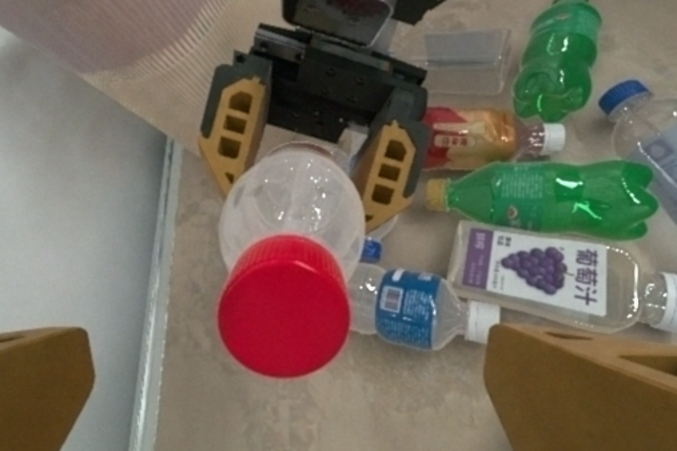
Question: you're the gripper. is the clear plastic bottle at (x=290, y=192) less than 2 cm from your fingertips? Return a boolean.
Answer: False

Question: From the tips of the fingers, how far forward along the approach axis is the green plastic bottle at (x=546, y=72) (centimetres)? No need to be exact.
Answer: 26 cm.

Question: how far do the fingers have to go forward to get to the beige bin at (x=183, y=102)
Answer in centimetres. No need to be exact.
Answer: 32 cm.

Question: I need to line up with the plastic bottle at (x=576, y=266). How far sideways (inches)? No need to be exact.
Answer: Right 8 in.

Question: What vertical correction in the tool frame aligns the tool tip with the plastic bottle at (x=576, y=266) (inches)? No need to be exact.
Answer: Down 2 in.

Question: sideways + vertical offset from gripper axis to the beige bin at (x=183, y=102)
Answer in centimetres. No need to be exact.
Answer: Left 13 cm / up 7 cm.

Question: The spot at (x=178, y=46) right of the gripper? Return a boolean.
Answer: False

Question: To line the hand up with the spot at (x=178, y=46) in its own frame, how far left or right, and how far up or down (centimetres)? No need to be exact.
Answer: Left 12 cm / up 12 cm.

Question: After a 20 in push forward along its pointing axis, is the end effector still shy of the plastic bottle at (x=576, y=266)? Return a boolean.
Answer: False

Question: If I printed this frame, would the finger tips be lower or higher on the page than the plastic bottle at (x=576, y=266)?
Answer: Lower.

